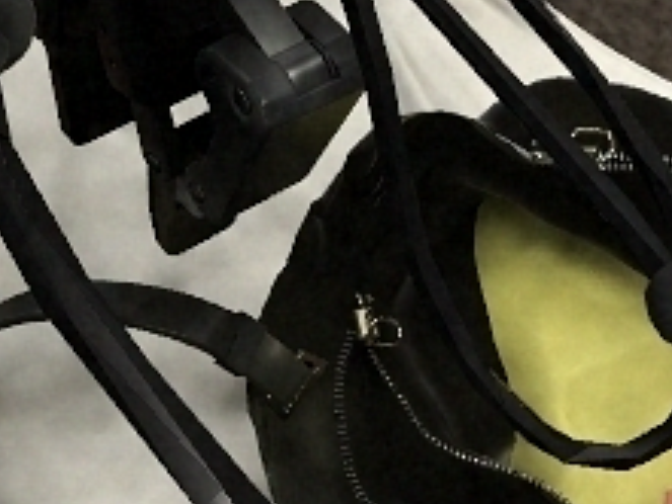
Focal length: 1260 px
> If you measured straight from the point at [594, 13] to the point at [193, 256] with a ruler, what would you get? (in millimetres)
1286
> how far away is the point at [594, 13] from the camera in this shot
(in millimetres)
1676
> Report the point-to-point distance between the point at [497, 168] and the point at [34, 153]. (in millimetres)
197
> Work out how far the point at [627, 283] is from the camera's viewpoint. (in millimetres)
449
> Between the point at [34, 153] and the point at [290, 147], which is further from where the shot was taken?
point at [34, 153]
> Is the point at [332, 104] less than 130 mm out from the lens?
no
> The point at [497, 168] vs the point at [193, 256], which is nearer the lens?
point at [497, 168]
